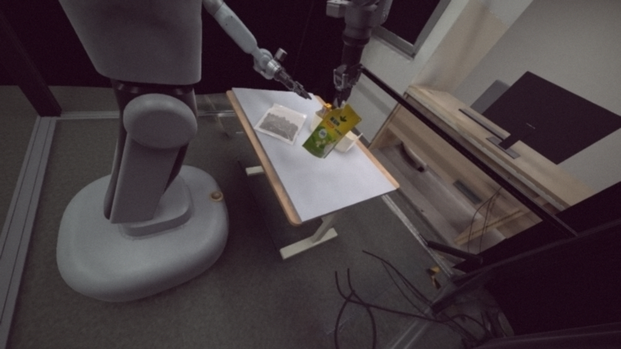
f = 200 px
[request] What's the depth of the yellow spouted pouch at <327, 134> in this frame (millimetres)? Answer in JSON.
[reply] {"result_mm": 684}
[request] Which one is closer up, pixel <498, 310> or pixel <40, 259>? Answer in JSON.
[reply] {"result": "pixel <40, 259>"}
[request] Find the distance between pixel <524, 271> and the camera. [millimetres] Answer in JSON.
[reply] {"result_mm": 1070}
